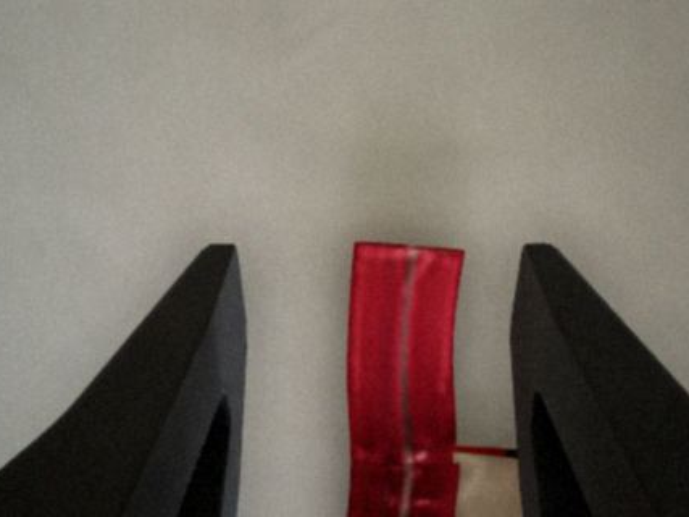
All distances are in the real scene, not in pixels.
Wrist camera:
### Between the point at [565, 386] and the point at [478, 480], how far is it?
4.4 centimetres.

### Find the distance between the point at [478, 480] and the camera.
11.8 centimetres.

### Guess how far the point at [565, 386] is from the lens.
7.8 centimetres.

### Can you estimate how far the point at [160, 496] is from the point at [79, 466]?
0.7 centimetres.

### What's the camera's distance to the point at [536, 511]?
9.1 centimetres.

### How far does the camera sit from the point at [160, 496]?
6.7 centimetres.

